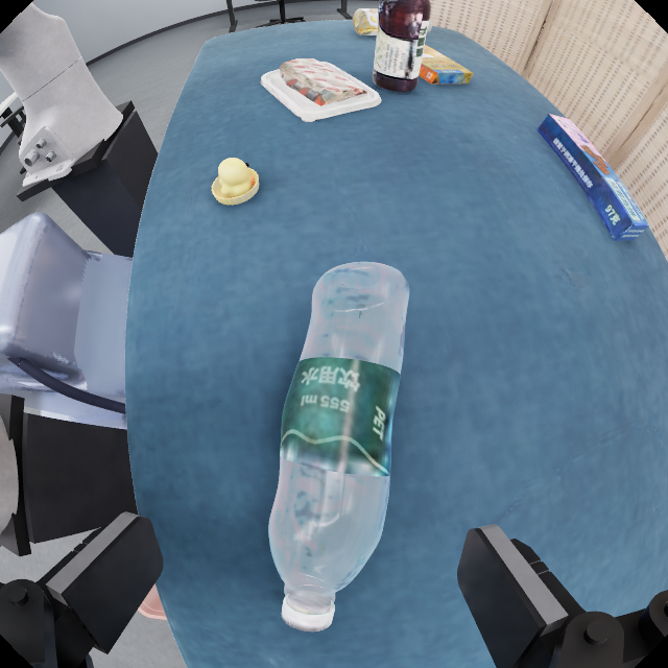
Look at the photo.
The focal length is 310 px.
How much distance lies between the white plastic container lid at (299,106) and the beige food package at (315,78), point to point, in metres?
Approximately 0.059 m.
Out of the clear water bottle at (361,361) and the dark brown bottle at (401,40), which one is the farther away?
It would be the dark brown bottle.
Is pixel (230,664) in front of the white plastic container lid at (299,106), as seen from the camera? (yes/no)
Yes.
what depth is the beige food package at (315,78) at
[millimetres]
The beige food package at (315,78) sits about 314 mm away.
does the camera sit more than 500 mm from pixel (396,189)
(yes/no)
No.
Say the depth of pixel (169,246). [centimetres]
The depth is 25.2 cm.
